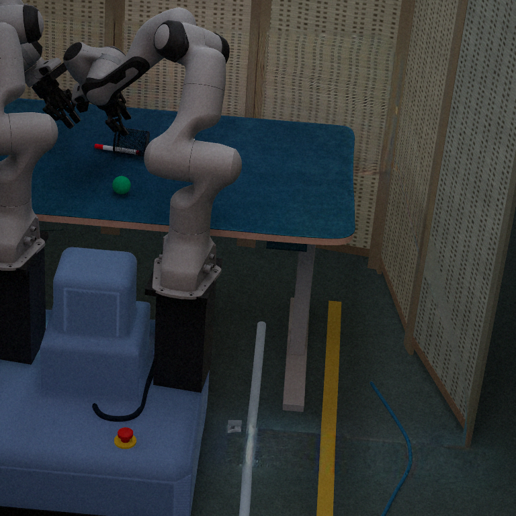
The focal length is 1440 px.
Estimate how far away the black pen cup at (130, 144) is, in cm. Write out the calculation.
True size ≈ 7.9 cm
Opposite edges: (129, 154), (132, 129)
Size in pixels = √((132 − 129)² + (154 − 129)²) = 25 px
Depth = focal length × true size ÷ size in pixels = 1440 × 7.9 ÷ 25 = 455.0 cm
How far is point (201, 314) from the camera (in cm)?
394.2
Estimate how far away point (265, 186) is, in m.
4.379
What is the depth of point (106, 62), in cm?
410.9
